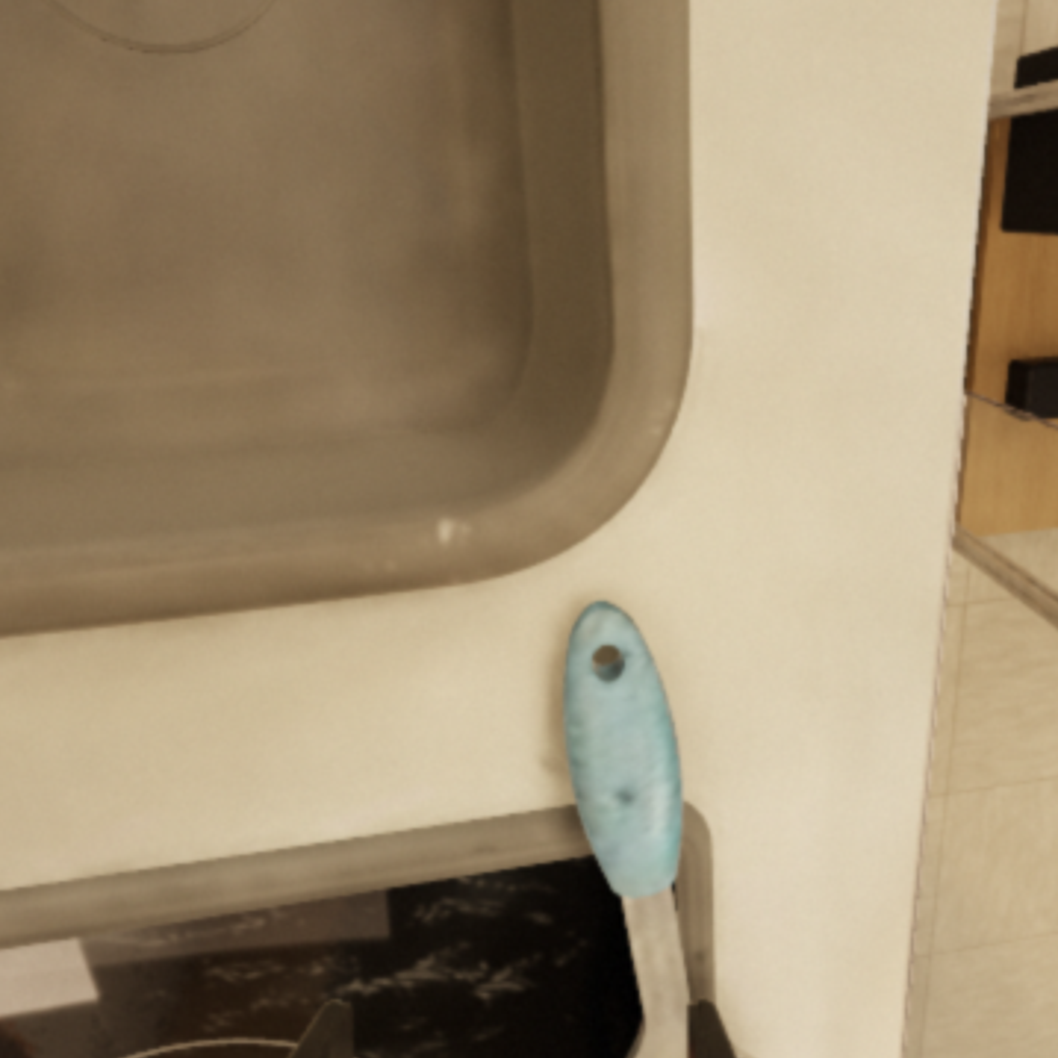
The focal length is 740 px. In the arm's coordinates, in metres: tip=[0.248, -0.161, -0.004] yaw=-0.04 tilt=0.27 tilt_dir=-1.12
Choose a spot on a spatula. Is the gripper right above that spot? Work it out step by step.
Spatula: pixel (640, 735)
Spot straight below the gripper: (512, 731)
Offset right in the image ≈ 0.022 m
Offset up in the image ≈ 0.006 m
Image right, in the arm's axes = (cos(yaw), sin(yaw)) = (cos(-0.04), sin(-0.04)) = (0.999, -0.040)
Image up, in the arm's axes = (-sin(yaw), cos(yaw)) = (0.040, 0.999)
Move = offset right · image right + offset up · image up = 0.022 · (0.999, -0.040) + 0.006 · (0.040, 0.999) = (0.022, 0.005) m
Target = tip + move = (0.248, -0.161) + (0.022, 0.005) = (0.270, -0.156) m
Length of the move = √(0.022² + 0.005²) = 0.023 m
Lined up (within 0.02 m)? 0.023 ≥ 0.02, so no
